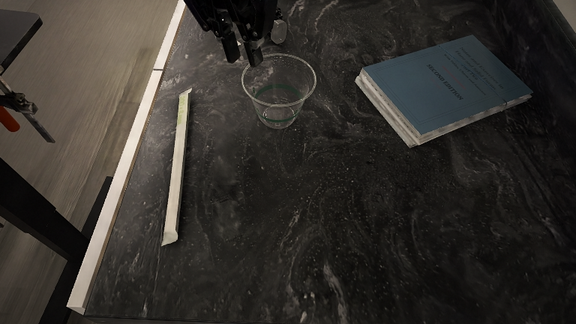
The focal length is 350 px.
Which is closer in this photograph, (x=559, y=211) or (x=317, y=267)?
(x=317, y=267)

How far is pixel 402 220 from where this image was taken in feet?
1.459

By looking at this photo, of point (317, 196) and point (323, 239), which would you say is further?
point (317, 196)

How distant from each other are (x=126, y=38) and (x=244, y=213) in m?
1.870

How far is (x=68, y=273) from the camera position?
1.139 meters

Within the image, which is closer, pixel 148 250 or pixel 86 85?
pixel 148 250

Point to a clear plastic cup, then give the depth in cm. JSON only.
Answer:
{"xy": [284, 114], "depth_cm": 47.4}

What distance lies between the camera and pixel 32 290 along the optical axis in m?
1.181

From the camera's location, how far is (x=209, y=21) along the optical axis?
1.489 feet

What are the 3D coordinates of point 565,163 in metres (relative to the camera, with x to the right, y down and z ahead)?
(0.397, 0.002, 0.507)

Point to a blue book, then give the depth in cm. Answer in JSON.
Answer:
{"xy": [481, 83], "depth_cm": 56.0}

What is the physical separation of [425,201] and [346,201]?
105mm

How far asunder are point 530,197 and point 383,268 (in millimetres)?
237

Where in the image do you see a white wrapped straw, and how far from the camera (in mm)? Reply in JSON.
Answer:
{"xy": [184, 103], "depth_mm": 518}

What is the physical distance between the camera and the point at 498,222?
0.451 meters

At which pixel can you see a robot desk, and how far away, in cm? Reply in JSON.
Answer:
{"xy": [28, 23], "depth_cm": 73.3}

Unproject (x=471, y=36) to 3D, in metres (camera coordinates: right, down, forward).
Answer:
(0.325, -0.222, 0.628)

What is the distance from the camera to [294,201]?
45.2 centimetres

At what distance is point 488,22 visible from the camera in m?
0.704

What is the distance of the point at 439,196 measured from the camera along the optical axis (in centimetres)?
46.8

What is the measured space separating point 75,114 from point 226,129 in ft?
4.678
